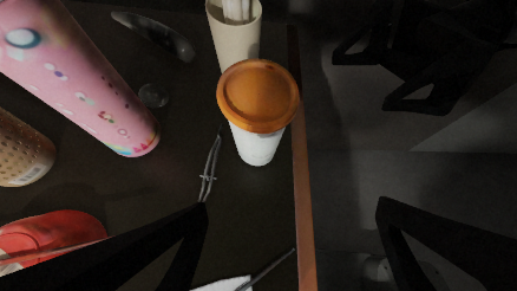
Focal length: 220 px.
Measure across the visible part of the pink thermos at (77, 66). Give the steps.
Real span ≈ 6.6 cm
Opposite edges: (50, 106), (94, 43)
Span in the image = sqrt((94 - 50)^2 + (106 - 43)^2) = 77 px
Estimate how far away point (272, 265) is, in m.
0.263
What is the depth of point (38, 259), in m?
0.199
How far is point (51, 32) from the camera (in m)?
0.145
